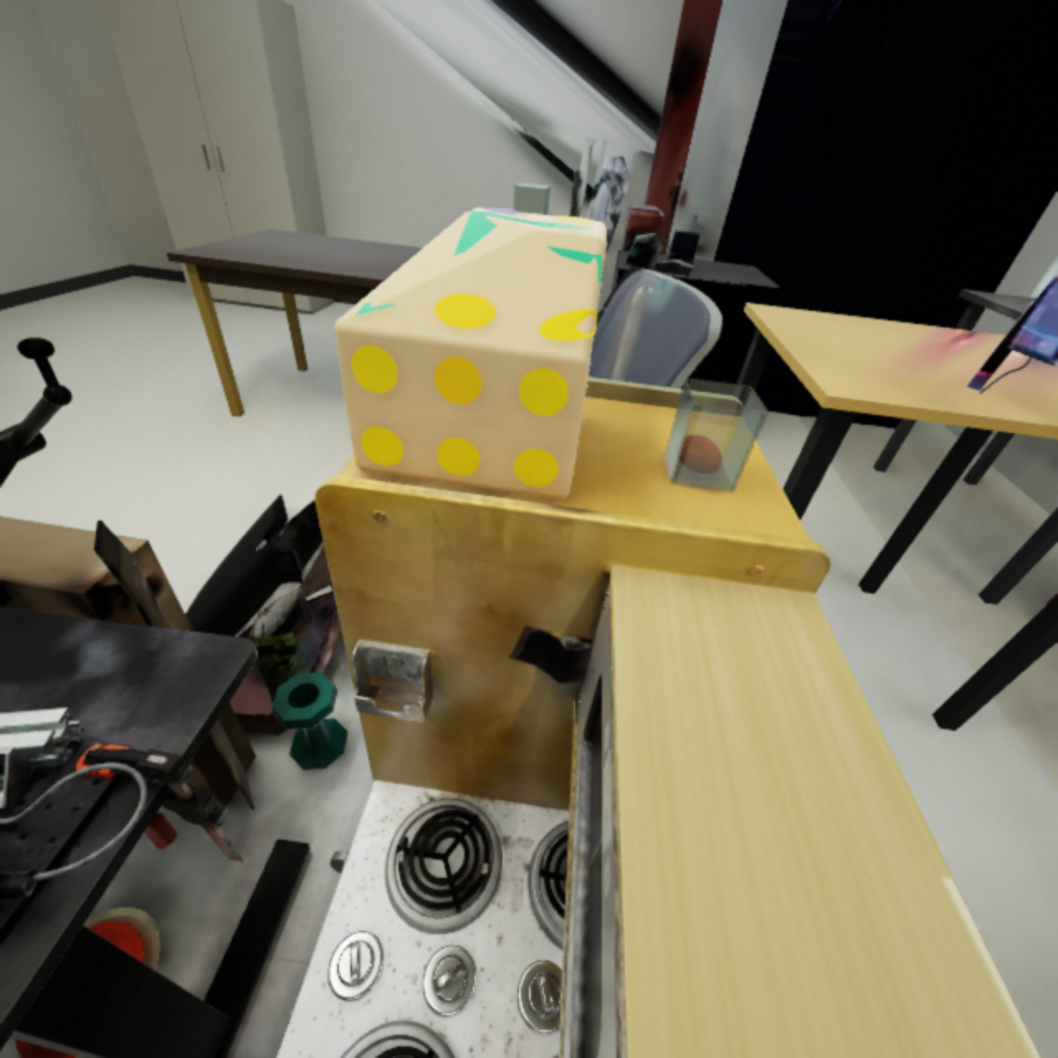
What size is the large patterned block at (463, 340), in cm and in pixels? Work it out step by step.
Actual size ≈ 21.3 cm
Opposite edges: (443, 482), (482, 208)
Apparent size = √((482 - 443)² + (482 - 208)²) = 277 px
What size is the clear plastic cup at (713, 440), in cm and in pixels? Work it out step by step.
Actual size ≈ 9.7 cm
Opposite edges: (701, 489), (729, 383)
Apparent size = √((729 - 701)² + (489 - 383)²) = 110 px
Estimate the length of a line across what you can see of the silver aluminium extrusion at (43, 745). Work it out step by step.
Actual size ≈ 5.4 cm
Opposite edges: (40, 709), (45, 766)
Apparent size = √((45 - 40)² + (766 - 709)²) = 57 px
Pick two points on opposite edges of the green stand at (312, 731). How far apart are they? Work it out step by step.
Actual size ≈ 24.8 cm
Opposite edges: (298, 672), (321, 768)
Apparent size = √((321 - 298)² + (768 - 672)²) = 99 px
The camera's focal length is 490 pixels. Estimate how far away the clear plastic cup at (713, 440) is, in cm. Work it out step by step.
Distance = focal length · actual size / apparent size = 490 · 9.7 / 110 = 43.2 cm
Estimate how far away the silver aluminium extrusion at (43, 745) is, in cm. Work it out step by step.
Distance = focal length · actual size / apparent size = 490 · 5.4 / 57 = 46.4 cm
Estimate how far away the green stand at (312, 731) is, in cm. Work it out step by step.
Distance = focal length · actual size / apparent size = 490 · 24.8 / 99 = 122.7 cm
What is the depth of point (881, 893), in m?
0.22
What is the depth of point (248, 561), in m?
1.52
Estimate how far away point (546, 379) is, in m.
0.34
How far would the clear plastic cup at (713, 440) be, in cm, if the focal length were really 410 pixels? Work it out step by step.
Distance = focal length · actual size / apparent size = 410 · 9.7 / 110 = 36.2 cm
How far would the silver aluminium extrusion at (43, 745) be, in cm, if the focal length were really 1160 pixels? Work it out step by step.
Distance = focal length · actual size / apparent size = 1160 · 5.4 / 57 = 109.9 cm
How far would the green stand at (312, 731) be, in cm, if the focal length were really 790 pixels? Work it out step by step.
Distance = focal length · actual size / apparent size = 790 · 24.8 / 99 = 197.9 cm
